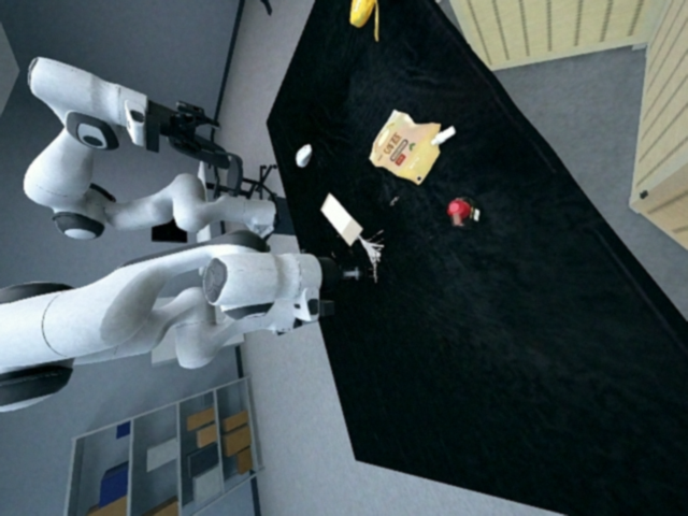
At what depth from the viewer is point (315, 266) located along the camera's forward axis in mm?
393

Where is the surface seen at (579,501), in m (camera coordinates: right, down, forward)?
(0.337, 0.348, 0.299)

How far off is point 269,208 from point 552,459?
1119 mm

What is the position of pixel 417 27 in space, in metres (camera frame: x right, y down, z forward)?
(0.174, -0.545, 0.494)

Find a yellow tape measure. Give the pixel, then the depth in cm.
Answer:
(361, 10), 58.6 cm

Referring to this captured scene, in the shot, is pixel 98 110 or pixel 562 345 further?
pixel 98 110

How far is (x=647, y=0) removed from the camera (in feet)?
1.883

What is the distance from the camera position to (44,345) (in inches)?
11.79

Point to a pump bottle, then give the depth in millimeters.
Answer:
[469, 225], 364 millimeters

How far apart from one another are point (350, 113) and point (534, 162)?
1.726 ft

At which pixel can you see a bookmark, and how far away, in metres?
(350, 229), 0.647 metres

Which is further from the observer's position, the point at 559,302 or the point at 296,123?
the point at 296,123

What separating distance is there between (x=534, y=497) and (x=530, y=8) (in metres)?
1.273

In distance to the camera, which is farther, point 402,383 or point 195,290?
point 195,290

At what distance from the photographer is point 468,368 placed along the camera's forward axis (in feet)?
1.333

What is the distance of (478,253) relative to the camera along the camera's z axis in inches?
15.56

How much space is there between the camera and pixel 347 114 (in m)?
0.671

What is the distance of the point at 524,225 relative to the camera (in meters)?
0.348

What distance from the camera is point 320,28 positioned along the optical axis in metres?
0.787

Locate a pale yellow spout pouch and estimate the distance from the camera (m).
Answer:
(403, 147), 0.494 m

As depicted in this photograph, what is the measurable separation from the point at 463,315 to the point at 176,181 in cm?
107.5
